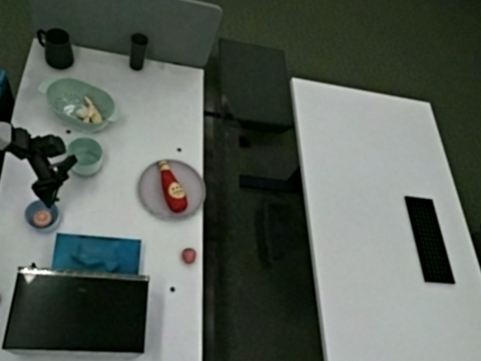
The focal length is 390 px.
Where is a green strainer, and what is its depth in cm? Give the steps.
Pixel: (60, 86)
Edges: (38, 87), (116, 120)
Apparent size = sqrt((116 - 38)^2 + (120 - 87)^2) = 85 px
True size ≈ 31.1 cm
Depth = focal length * true size / apparent size = 390 * 31.1 / 85 = 142.7 cm
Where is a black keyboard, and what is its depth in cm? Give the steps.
Pixel: (426, 225)
Edges: (418, 197), (440, 283)
Apparent size = sqrt((440 - 418)^2 + (283 - 197)^2) = 89 px
True size ≈ 35.4 cm
Depth = focal length * true size / apparent size = 390 * 35.4 / 89 = 155.1 cm
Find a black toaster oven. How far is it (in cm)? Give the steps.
Pixel: (91, 295)
Edges: (13, 291), (147, 302)
Apparent size = sqrt((147 - 13)^2 + (302 - 291)^2) = 134 px
True size ≈ 36.9 cm
Depth = focal length * true size / apparent size = 390 * 36.9 / 134 = 107.4 cm
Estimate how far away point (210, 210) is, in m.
2.224
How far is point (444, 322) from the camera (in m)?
1.423
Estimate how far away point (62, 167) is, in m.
1.181
